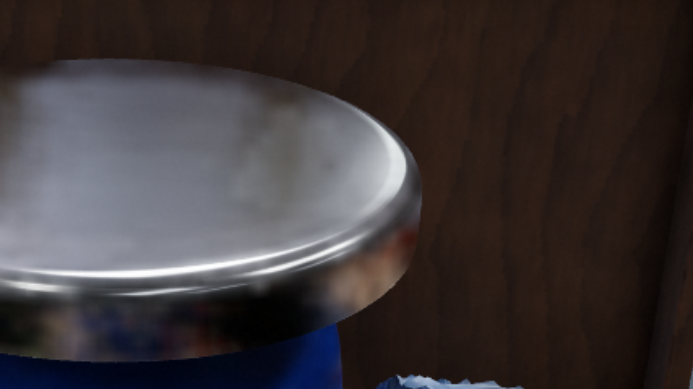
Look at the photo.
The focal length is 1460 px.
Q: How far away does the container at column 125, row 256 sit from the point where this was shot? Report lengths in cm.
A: Roughly 9.2 cm.
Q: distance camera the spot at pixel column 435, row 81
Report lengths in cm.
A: Looks like 18.0 cm.
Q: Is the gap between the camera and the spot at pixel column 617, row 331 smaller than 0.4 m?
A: yes
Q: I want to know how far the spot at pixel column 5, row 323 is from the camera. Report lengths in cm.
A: The spot at pixel column 5, row 323 sits about 9.0 cm away.
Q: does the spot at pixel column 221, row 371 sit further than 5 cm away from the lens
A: yes
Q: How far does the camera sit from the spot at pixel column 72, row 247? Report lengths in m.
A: I'd estimate 0.093 m.
